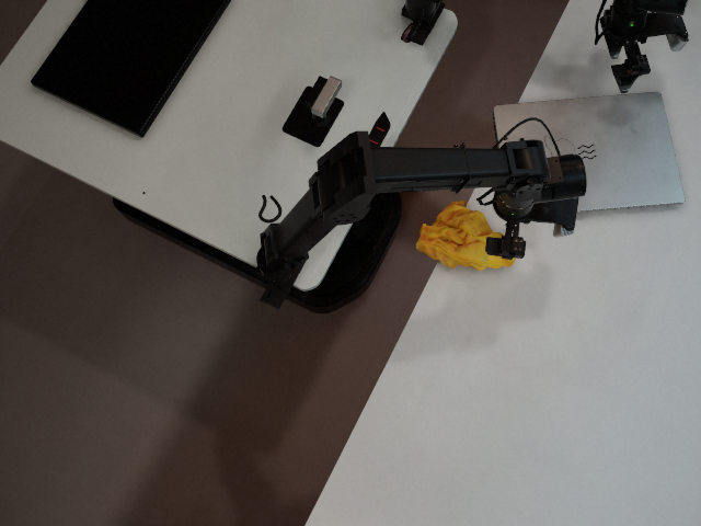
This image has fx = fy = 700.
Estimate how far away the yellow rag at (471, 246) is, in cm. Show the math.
Physical size: about 14.4 cm
Endpoints: (435, 221), (500, 267)
Apparent size = sqrt((500 - 435)^2 + (267 - 221)^2) = 80 px
Depth = focal length * physical size / apparent size = 700 * 14.4 / 80 = 126.0 cm
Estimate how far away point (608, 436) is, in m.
1.184
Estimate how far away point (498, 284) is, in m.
1.265
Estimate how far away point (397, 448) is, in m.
1.188
